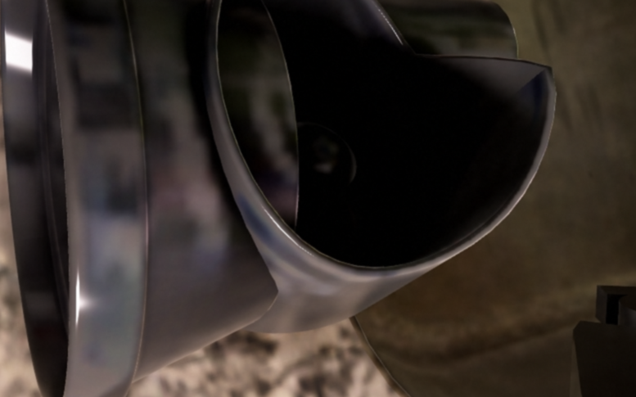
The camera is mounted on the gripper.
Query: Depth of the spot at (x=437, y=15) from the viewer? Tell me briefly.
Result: 202mm, roughly.
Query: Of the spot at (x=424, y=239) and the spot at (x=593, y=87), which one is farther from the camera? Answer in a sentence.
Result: The farther one is the spot at (x=593, y=87).
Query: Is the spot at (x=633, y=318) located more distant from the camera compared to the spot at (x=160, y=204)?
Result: no
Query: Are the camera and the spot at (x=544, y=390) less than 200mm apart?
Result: no
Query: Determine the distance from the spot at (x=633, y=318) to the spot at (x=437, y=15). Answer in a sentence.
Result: That's roughly 142mm.
